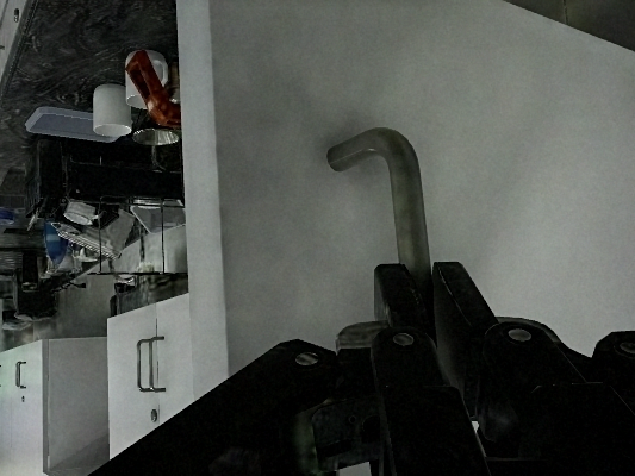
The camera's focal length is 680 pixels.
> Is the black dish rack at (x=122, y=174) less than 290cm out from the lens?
Yes
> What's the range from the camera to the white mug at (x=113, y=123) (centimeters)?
139.1cm
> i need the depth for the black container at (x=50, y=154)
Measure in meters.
1.672m
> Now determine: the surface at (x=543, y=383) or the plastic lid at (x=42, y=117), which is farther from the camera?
The plastic lid at (x=42, y=117)
